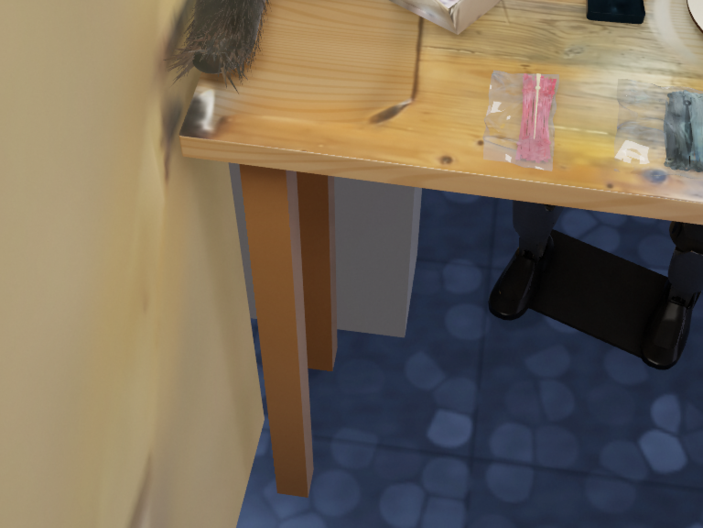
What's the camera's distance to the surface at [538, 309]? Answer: roughly 2.0m
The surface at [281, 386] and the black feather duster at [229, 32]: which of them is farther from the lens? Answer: the surface at [281, 386]
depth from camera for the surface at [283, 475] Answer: roughly 1.7m
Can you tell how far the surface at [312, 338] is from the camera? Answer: roughly 1.8m
